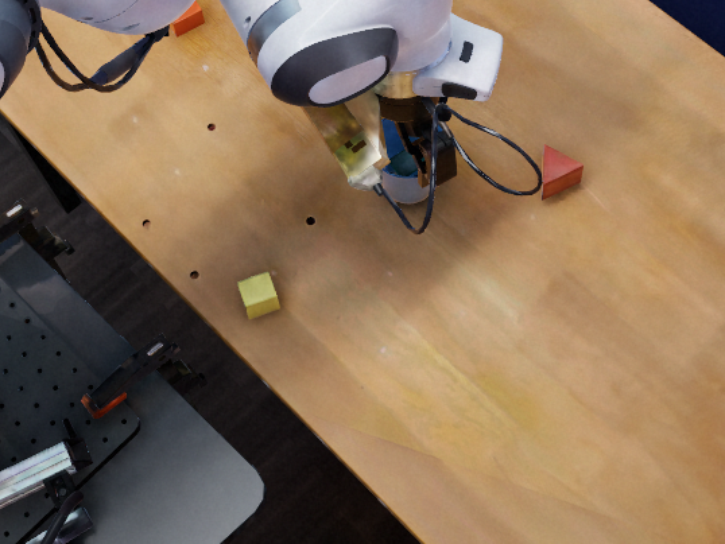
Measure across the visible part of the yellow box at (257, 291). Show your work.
Actual span ≈ 4.1 cm
Opposite edges: (252, 276), (265, 313)
Span in the image = √((265 - 252)² + (313 - 276)²) = 39 px
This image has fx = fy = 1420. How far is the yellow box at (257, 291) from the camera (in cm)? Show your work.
Depth = focal length · actual span / span in the image = 1420 · 4.1 / 39 = 149.3 cm
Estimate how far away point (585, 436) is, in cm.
136.3
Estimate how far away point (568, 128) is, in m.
1.515
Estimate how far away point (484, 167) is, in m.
1.503
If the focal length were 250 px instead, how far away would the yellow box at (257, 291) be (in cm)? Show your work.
Depth = focal length · actual span / span in the image = 250 · 4.1 / 39 = 26.3 cm
